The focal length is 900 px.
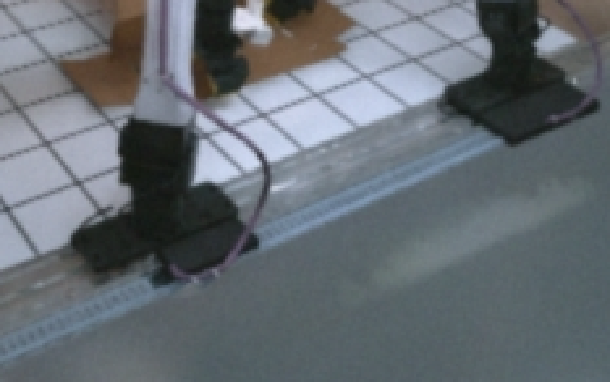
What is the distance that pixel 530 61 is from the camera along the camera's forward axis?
1339 millimetres

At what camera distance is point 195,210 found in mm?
1100

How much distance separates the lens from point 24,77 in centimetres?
133.8

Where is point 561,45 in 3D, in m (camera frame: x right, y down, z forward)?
(0.425, -0.245, 1.537)

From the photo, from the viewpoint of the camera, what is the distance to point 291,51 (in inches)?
57.24

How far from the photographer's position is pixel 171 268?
1.030m

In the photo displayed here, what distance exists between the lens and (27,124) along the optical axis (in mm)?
1247

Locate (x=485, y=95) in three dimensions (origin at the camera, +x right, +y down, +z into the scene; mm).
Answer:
(264, -143, 1352)

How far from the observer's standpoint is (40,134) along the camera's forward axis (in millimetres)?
1231

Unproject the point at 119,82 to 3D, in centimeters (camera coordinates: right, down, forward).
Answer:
(-28.4, -16.6, 134.3)

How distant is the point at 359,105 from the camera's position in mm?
1351

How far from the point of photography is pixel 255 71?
4.566 ft

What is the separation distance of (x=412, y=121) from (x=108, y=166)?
0.448 meters
